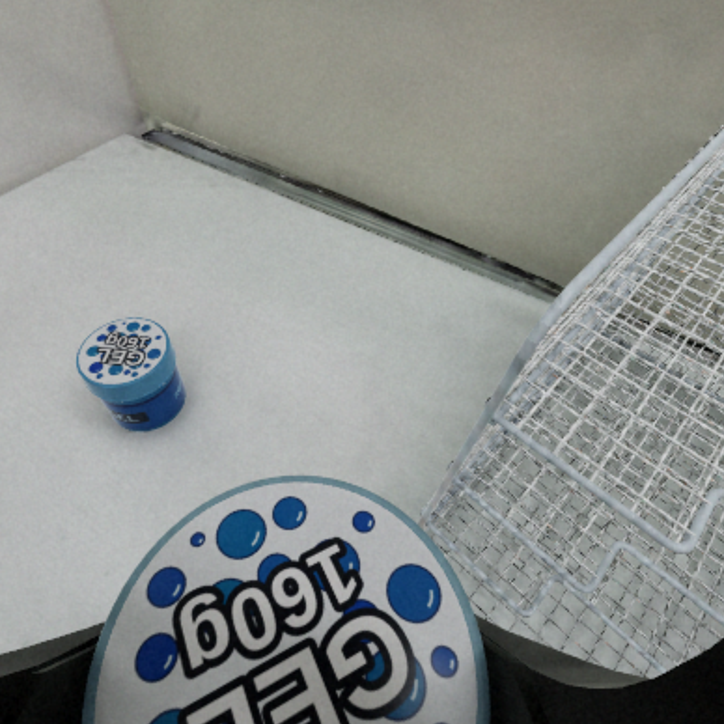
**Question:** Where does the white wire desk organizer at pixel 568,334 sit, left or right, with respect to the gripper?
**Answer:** Right

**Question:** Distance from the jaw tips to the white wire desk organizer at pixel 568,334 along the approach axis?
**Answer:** 83 millimeters

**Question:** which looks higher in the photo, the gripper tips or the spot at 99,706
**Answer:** The gripper tips

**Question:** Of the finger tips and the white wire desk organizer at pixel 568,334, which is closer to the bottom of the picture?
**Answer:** The finger tips

